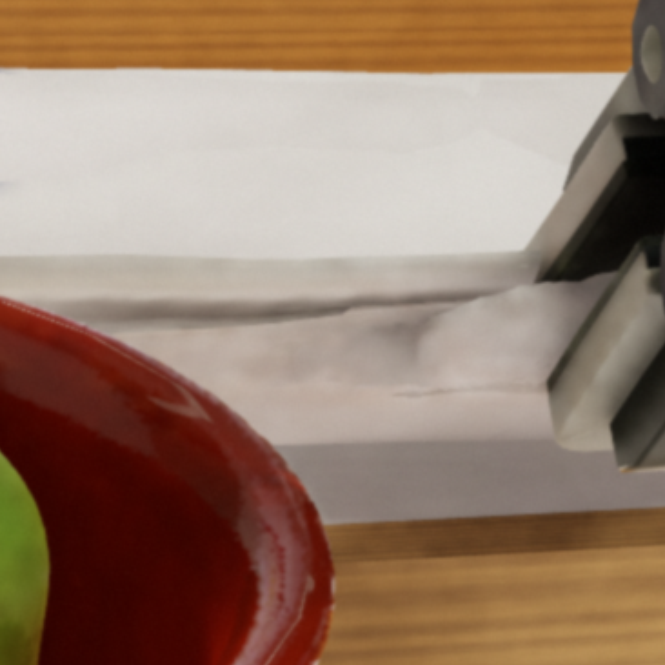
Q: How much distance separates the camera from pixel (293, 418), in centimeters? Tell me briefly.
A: The depth at pixel (293, 418) is 44.8 centimetres.
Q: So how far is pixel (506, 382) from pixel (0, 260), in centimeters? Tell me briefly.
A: The distance separating pixel (506, 382) and pixel (0, 260) is roughly 5.2 centimetres.
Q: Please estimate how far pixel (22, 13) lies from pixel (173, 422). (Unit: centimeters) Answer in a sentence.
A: In the real scene, pixel (22, 13) and pixel (173, 422) are separated by 25.3 centimetres, point to point.
